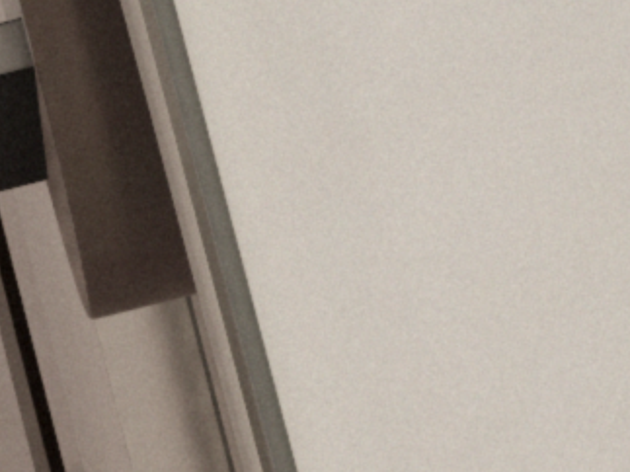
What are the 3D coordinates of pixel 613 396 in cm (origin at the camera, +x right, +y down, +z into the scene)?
(2.4, 1.3, 61.4)

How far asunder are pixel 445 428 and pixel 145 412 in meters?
0.257

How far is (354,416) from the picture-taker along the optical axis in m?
0.613

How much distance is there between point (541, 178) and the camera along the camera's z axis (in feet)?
2.021

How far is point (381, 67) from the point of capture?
61.7 cm

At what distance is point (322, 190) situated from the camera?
2.019ft

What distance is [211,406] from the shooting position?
725 millimetres

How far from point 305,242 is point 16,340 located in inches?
6.06

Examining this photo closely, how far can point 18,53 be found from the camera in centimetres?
65.8

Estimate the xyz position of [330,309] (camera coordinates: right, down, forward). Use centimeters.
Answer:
(0.1, 0.6, 61.4)

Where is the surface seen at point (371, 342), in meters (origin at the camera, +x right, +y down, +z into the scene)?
(0.005, 0.009, 0.614)

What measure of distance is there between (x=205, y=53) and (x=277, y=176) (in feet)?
0.038

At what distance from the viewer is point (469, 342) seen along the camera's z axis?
614mm

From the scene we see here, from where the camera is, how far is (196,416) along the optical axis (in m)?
0.759

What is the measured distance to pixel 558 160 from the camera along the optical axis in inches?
24.27

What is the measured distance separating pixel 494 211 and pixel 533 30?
0.050ft
